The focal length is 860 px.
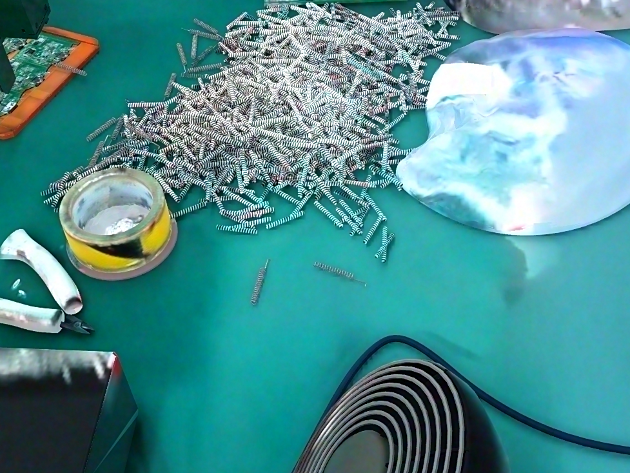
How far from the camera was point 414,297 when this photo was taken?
30.97 inches

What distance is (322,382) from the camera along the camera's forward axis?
2.404ft

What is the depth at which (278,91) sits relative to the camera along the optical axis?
93.9cm

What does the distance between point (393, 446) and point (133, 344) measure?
307mm

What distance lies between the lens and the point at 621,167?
853 mm

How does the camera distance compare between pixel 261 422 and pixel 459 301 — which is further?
pixel 459 301

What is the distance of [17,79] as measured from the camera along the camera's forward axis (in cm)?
100.5

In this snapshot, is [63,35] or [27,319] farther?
[63,35]

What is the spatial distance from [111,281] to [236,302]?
0.123 m

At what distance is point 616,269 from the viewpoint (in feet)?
2.617

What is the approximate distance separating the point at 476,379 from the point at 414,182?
223 mm

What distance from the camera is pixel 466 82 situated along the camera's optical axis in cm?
94.0

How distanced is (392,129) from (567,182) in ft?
0.650

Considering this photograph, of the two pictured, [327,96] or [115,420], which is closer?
[115,420]

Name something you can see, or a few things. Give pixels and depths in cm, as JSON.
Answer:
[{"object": "white handled pliers", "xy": [25, 253], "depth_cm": 81.5}, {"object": "yellow cylinder", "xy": [138, 226], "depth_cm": 79.4}, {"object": "plastic bag", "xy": [490, 138], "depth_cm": 87.8}, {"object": "dark blue cable", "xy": [429, 354], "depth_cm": 73.9}]

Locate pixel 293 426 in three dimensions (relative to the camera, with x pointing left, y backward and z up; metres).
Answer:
(0.017, -0.707, -0.155)

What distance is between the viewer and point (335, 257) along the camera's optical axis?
821 mm

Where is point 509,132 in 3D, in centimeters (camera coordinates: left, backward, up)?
(-20.4, -89.6, 10.9)
